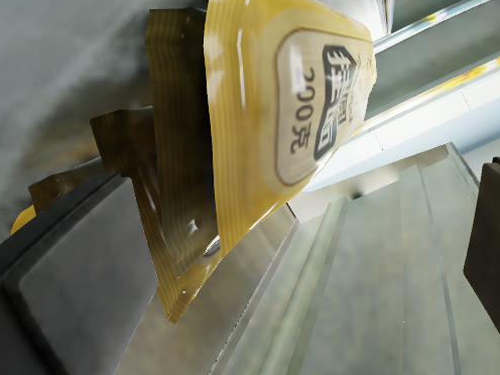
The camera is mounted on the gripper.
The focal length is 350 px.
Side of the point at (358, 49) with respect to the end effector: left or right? right
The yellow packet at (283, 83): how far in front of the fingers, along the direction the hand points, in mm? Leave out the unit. 49
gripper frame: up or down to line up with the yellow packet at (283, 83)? up
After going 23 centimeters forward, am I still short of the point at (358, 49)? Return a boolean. False
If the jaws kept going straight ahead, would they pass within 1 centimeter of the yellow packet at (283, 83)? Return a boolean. False
